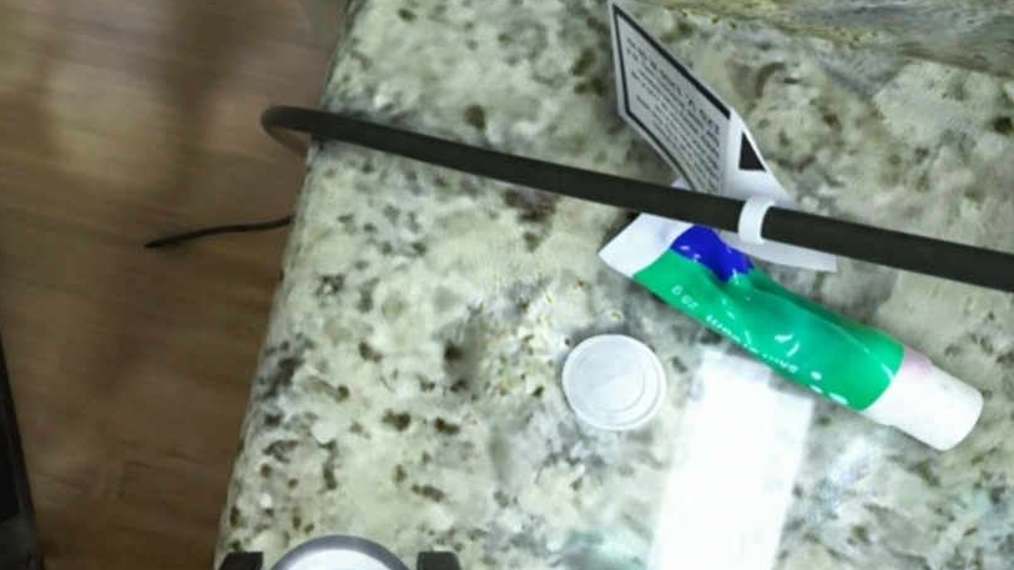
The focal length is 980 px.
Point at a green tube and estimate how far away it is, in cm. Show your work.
Position in the image: (874, 371)
Endpoints: (625, 229), (916, 403)
Apparent size = sqrt((916 - 625)**2 + (403 - 229)**2) = 339 px
Actual size ~ 9.9 cm
Distance from the camera = focal length * actual size / apparent size = 980 * 9.9 / 339 = 28.6 cm
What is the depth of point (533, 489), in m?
0.325
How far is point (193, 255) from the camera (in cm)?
117.5
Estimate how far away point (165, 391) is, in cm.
118.0
